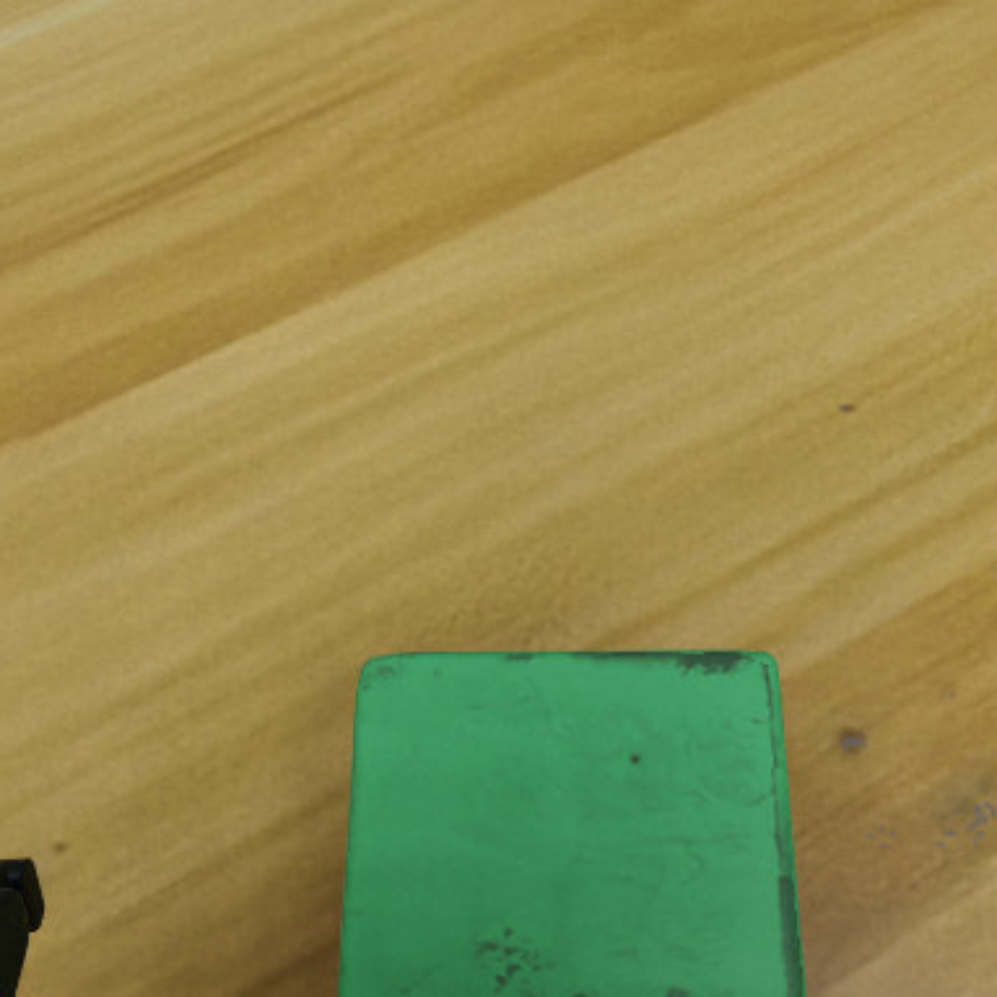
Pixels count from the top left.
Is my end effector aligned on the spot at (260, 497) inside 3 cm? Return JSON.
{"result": false}

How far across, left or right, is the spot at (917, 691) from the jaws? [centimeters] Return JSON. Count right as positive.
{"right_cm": 5.5}

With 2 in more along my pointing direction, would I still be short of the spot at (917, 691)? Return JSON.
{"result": true}

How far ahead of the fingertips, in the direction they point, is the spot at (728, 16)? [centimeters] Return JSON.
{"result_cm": 21.2}

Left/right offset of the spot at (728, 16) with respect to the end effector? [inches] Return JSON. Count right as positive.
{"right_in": 1.3}

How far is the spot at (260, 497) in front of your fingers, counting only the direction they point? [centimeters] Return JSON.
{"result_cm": 12.6}

